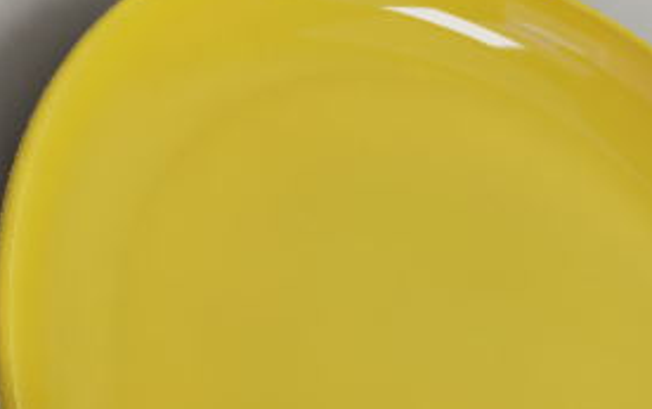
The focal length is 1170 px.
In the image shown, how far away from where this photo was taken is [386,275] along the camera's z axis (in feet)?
0.731

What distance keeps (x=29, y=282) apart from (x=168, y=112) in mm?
52

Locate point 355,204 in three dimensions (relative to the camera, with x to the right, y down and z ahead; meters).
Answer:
(0.006, 0.000, 0.229)

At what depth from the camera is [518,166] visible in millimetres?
258

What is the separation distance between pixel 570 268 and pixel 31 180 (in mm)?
119

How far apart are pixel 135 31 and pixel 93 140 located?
0.023 m

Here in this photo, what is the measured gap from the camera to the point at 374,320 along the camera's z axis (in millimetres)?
216

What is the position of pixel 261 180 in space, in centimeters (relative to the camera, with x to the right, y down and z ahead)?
(-1.2, -0.4, 22.1)

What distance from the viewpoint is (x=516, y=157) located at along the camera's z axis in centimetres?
26.0

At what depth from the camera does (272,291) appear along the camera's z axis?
0.683 feet

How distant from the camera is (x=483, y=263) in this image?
9.33 inches

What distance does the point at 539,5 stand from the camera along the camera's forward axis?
270 mm

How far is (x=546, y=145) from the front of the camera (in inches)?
10.51

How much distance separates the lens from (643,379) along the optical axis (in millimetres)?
241

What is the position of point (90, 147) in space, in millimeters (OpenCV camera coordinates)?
(-41, -10, 200)
